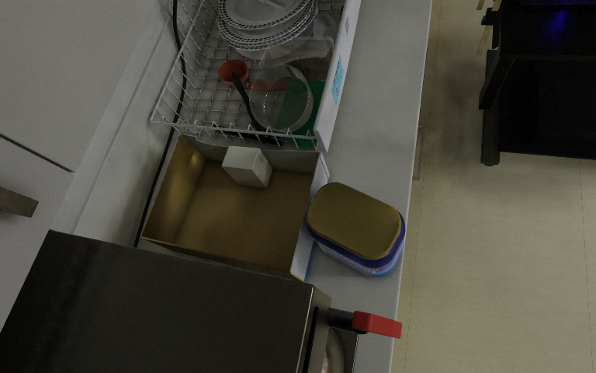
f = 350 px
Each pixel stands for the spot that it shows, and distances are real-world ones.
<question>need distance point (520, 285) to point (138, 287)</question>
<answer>1482 mm.</answer>
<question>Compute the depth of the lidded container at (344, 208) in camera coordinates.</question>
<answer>587 mm.</answer>
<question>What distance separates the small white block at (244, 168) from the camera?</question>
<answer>719 mm.</answer>
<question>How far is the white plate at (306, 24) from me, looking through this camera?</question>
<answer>869 mm.</answer>
